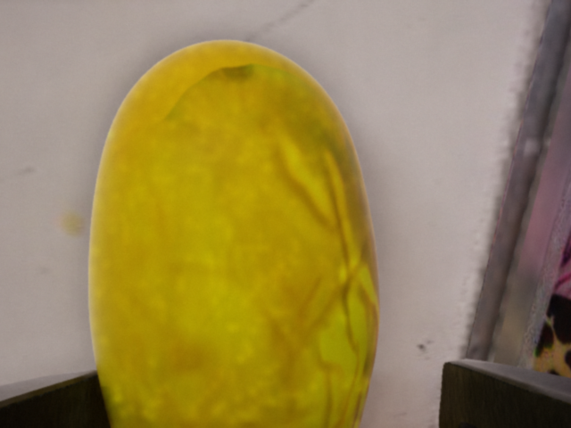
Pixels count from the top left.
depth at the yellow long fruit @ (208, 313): 9.2 cm.
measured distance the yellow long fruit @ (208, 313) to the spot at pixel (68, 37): 5.7 cm.
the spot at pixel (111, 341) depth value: 10.0 cm.
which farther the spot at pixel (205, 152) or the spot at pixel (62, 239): The spot at pixel (62, 239).
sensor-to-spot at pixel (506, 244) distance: 23.0 cm.
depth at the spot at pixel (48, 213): 13.1 cm.
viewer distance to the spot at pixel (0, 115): 12.2 cm.
